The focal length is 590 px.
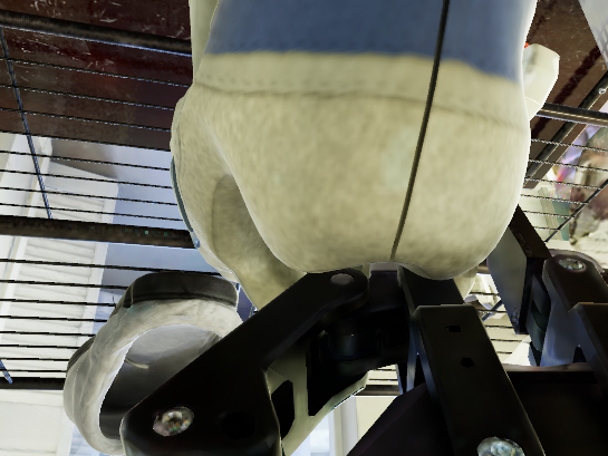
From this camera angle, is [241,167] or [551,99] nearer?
[241,167]

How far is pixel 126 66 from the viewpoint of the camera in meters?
0.669

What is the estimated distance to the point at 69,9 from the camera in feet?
1.993

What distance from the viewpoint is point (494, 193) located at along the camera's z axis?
102 mm

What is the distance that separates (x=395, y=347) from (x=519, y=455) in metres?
0.055

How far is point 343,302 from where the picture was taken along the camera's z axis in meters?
0.117

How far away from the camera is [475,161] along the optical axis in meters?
0.099

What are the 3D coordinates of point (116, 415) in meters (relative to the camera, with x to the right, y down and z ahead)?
(-0.167, 0.169, 0.548)

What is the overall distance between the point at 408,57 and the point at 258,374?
0.058 m

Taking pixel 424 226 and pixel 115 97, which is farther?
pixel 115 97

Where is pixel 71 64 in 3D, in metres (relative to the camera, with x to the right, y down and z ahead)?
(-0.249, -0.178, 0.667)

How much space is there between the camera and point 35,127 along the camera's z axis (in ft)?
2.465

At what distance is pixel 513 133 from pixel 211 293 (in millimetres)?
301

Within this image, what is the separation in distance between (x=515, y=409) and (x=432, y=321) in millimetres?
23

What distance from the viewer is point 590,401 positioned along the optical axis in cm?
9.0

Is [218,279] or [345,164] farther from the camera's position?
[218,279]

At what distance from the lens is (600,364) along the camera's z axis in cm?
9.0
